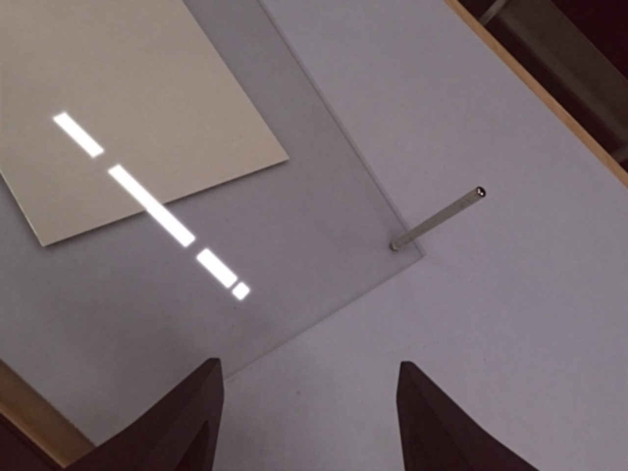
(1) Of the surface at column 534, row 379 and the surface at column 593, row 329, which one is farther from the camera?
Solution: the surface at column 593, row 329
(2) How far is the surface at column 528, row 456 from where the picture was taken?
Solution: 22.4 centimeters
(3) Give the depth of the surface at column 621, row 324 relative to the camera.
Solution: 32.8 centimeters
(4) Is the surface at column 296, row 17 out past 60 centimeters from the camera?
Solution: no
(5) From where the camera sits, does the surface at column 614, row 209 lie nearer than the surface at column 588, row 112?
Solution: yes
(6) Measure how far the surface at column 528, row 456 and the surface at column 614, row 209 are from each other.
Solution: 31.4 centimeters
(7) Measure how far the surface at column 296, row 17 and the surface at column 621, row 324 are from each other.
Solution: 35.9 centimeters
